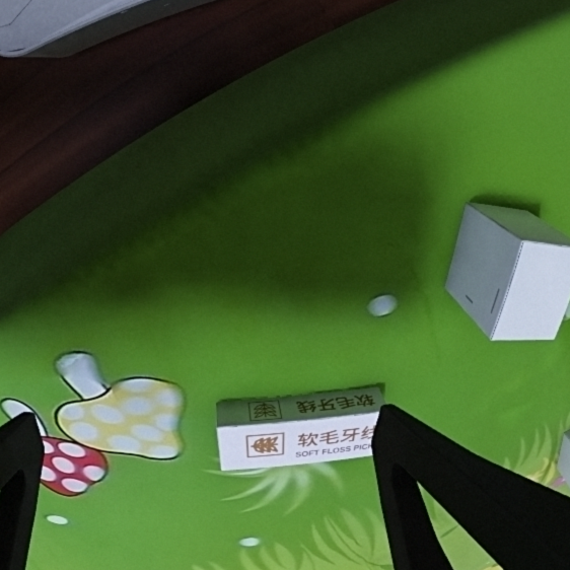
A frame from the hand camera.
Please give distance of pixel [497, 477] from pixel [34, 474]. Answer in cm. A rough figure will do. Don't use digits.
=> ten centimetres
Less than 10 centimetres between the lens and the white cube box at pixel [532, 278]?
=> nope
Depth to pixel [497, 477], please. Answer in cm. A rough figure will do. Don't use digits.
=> seven centimetres
